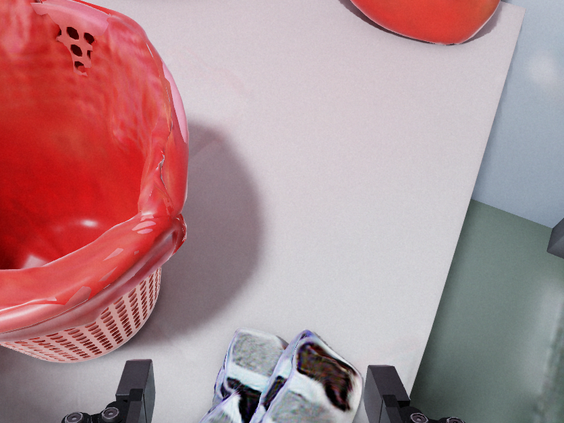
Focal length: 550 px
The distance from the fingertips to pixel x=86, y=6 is 39.9cm.
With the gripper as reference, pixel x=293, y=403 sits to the right.
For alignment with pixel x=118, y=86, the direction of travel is left.
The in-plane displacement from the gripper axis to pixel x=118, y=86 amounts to 10.7cm to the left and 3.6cm up.
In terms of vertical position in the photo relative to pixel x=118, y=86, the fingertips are further down.
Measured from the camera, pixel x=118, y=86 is 47.5cm away.
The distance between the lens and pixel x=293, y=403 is 54.0cm.
